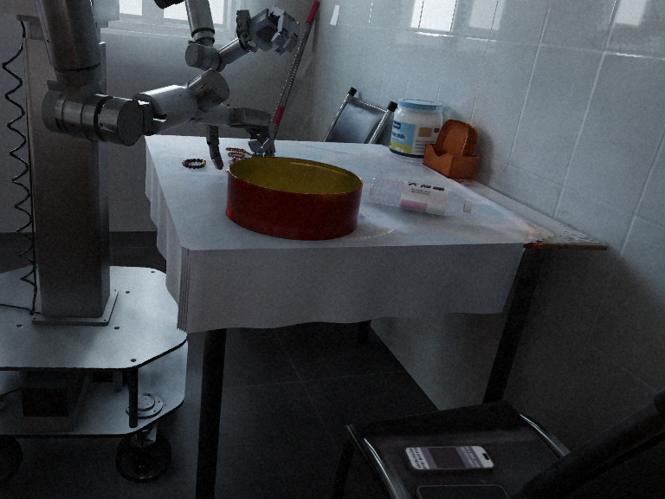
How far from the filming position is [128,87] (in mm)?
2636

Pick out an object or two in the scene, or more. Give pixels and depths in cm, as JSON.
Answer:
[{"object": "orange plate holder", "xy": [453, 169], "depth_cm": 162.1}, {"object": "lit phone", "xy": [454, 464], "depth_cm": 98.8}, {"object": "clear water bottle", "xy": [402, 197], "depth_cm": 126.3}, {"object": "white jar", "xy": [410, 125], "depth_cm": 173.6}]

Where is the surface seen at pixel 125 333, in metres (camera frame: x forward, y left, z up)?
(1.288, 0.491, -0.198)

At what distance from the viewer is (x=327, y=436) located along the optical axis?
167.0cm

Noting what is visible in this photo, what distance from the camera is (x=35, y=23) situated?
105.1 centimetres

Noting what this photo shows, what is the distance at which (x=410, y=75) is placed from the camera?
78.56 inches

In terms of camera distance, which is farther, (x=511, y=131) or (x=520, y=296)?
(x=511, y=131)

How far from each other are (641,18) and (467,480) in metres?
0.966

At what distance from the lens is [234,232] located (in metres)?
1.015

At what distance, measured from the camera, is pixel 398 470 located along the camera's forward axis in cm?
96.7

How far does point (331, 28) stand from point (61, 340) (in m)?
1.994

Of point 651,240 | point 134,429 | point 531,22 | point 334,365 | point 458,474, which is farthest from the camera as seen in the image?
point 334,365

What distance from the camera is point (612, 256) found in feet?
4.093

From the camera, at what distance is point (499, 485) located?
0.959 m

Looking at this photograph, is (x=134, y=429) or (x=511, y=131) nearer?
(x=134, y=429)

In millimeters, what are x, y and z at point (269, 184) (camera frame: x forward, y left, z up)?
(1246, 142, 147)

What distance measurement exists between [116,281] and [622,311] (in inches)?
49.16

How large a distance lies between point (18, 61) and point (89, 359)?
1.878 m
